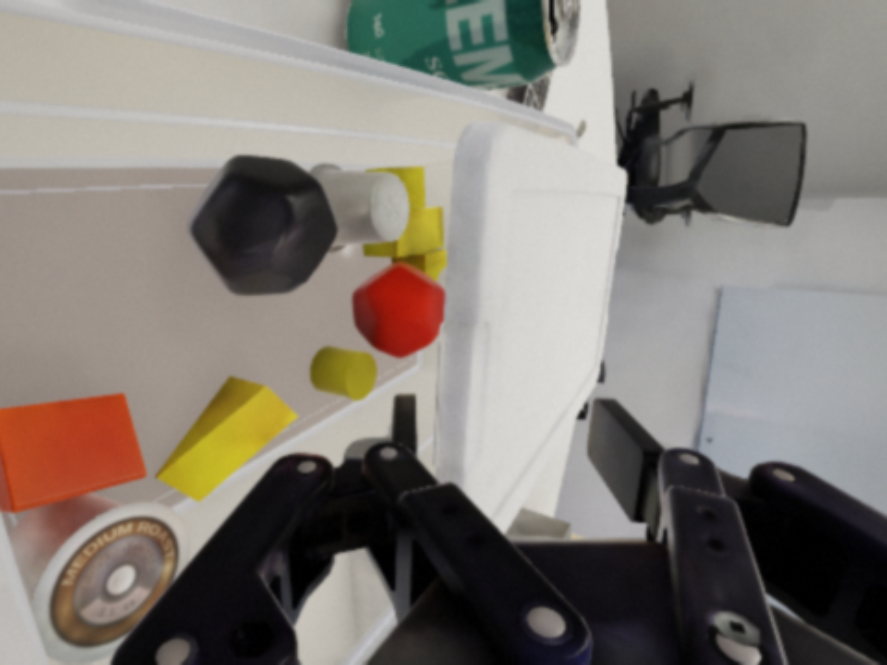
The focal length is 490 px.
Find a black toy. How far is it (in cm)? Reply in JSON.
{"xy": [250, 213], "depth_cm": 19.0}
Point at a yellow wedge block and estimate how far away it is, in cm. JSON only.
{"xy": [193, 475], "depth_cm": 23.0}
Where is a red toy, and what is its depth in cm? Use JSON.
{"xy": [392, 311], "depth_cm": 28.8}
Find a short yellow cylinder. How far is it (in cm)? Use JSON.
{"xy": [331, 374], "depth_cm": 28.4}
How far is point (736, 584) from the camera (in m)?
0.073
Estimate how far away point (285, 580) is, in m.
0.092
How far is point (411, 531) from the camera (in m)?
0.090
